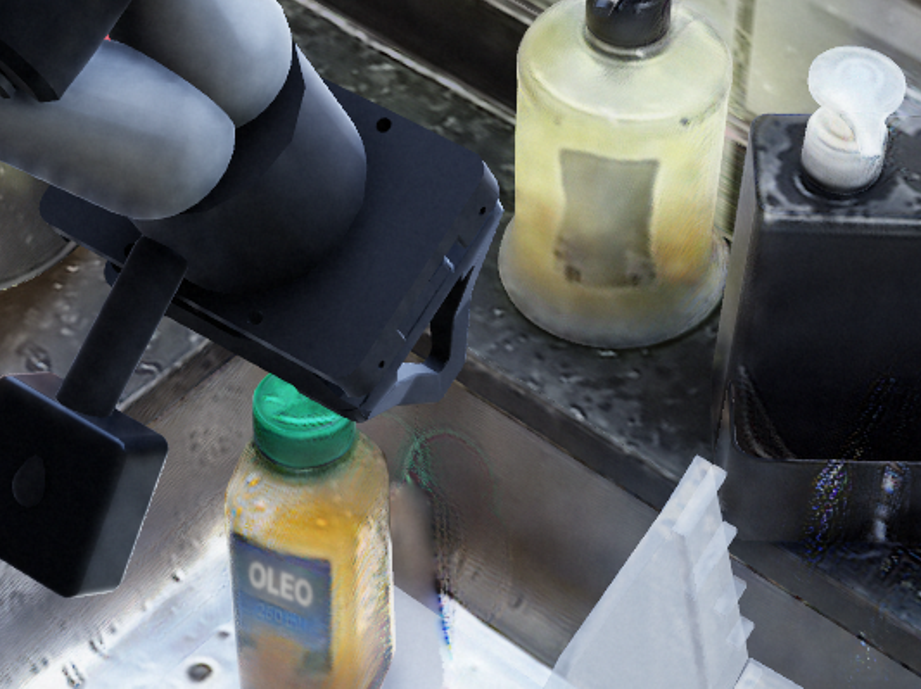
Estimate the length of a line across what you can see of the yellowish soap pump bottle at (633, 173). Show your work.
True size ~ 7.5 cm
Endpoints: (515, 169), (718, 176)
Size in pixels = sqrt((718 - 515)**2 + (176 - 169)**2) = 203 px
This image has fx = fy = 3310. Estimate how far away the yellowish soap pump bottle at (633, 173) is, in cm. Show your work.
Depth = focal length * true size / size in pixels = 3310 * 7.5 / 203 = 122.3 cm
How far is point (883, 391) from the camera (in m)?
1.168
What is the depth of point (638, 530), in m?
1.234
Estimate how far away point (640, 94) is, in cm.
117.1
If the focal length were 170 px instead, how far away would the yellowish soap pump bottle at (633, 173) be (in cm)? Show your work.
Depth = focal length * true size / size in pixels = 170 * 7.5 / 203 = 6.3 cm
